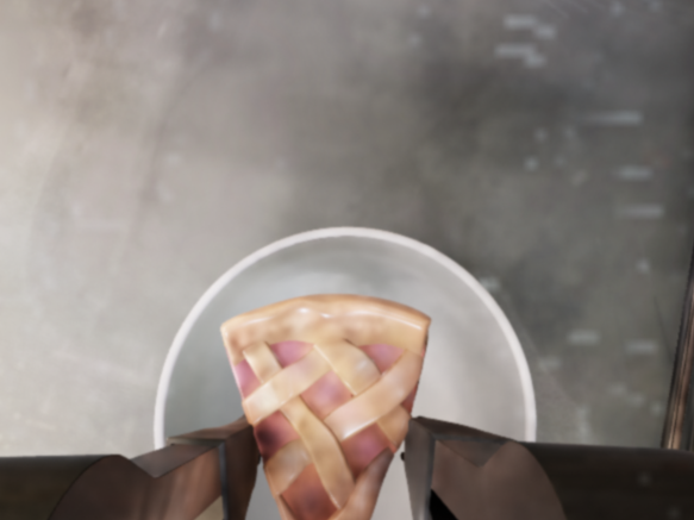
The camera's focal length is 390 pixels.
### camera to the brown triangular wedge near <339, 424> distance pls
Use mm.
Roughly 100 millimetres.

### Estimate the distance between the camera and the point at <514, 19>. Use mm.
Roughly 258 millimetres.

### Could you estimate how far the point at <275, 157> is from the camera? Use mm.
Roughly 248 millimetres.

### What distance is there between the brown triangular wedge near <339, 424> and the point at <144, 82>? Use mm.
Roughly 252 millimetres.

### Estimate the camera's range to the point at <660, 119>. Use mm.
Roughly 255 millimetres.

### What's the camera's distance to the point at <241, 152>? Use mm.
Roughly 247 millimetres.

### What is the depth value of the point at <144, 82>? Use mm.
Roughly 249 millimetres.

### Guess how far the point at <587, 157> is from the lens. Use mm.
Roughly 252 millimetres.

